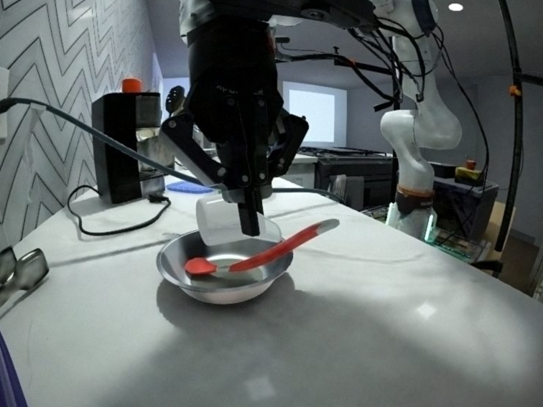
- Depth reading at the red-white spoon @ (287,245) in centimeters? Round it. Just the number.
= 21
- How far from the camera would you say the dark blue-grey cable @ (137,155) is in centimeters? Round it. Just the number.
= 28
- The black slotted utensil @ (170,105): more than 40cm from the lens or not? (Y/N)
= Y.
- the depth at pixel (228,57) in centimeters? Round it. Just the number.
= 14
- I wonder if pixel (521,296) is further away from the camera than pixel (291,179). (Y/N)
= N.
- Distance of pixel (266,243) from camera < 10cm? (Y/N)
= N.
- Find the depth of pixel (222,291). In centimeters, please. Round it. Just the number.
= 16
